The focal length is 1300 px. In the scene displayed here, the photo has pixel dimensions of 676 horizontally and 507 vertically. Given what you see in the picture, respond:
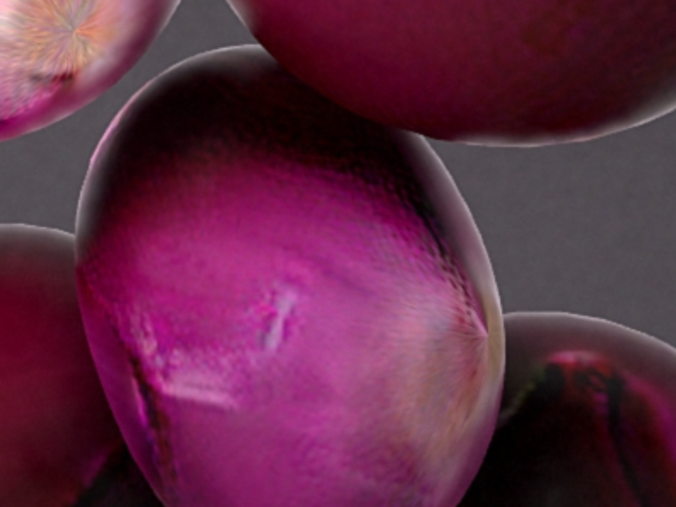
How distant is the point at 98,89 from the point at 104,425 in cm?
5.9

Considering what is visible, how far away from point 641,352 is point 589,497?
0.099 feet

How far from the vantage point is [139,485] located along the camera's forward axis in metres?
0.214

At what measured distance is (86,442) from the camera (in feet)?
0.687

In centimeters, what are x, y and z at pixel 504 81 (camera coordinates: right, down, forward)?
(2.0, -2.1, 15.6)

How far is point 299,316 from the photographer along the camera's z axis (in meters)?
0.170

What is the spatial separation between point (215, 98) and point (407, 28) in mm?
38

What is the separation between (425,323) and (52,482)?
2.87 inches

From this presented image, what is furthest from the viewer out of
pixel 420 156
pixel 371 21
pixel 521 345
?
pixel 521 345

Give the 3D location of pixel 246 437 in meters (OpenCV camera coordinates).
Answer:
(-0.012, 0.024, 0.173)

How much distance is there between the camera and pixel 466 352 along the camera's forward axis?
17.4cm

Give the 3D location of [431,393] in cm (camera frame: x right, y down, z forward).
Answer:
(1.2, 1.8, 17.2)

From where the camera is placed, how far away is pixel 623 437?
0.205 metres

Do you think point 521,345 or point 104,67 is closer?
point 104,67

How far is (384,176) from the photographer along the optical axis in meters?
0.179

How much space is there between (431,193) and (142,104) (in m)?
0.044

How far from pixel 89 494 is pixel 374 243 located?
0.070 meters

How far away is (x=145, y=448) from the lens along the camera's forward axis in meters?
0.187

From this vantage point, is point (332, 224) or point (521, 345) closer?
point (332, 224)

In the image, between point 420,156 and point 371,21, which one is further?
point 420,156

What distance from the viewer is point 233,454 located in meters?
0.174

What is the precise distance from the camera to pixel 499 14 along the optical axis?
0.490ft

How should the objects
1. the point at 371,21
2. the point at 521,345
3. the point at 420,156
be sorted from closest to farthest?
the point at 371,21, the point at 420,156, the point at 521,345
